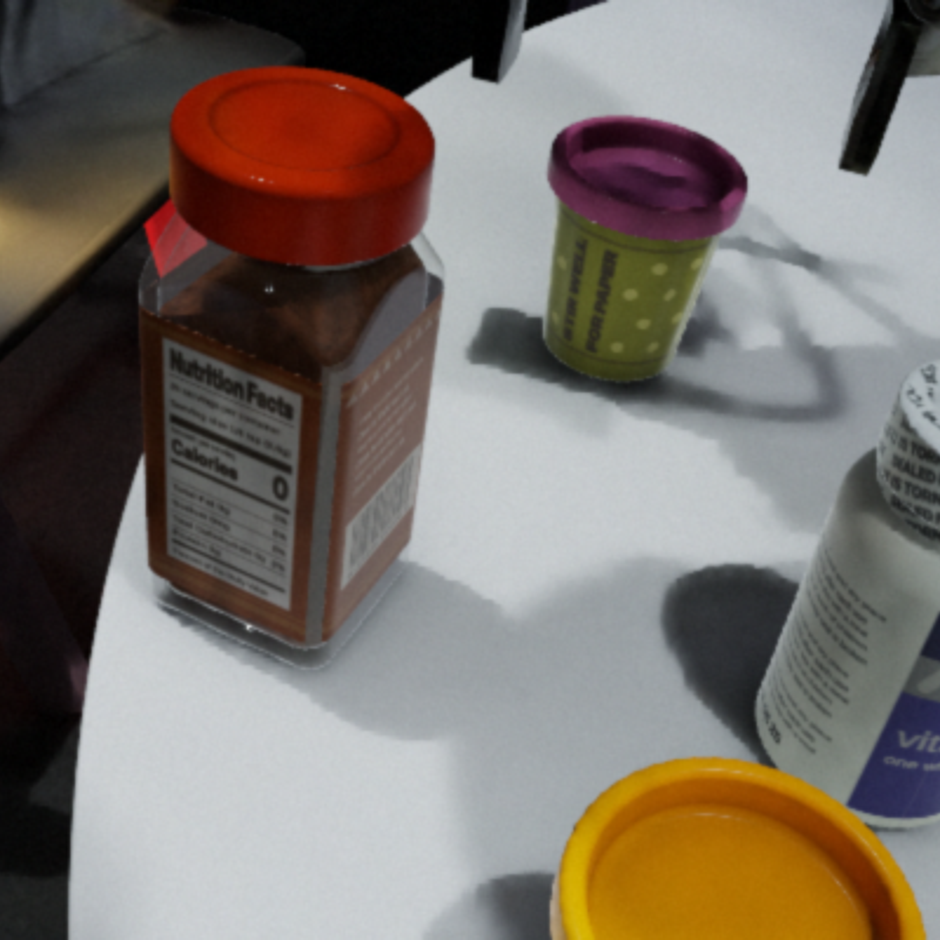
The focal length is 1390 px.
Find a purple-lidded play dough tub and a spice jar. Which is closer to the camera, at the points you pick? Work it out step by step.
Purple-lidded play dough tub: pixel (621, 318), depth ≈ 35.9 cm
Spice jar: pixel (292, 388), depth ≈ 23.7 cm
Comparison: 23.7 < 35.9
Closer to the camera: spice jar
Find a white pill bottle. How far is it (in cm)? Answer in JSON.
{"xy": [889, 689], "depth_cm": 25.1}
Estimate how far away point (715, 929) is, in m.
0.19
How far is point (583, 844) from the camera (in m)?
0.19
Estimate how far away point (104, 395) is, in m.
1.49
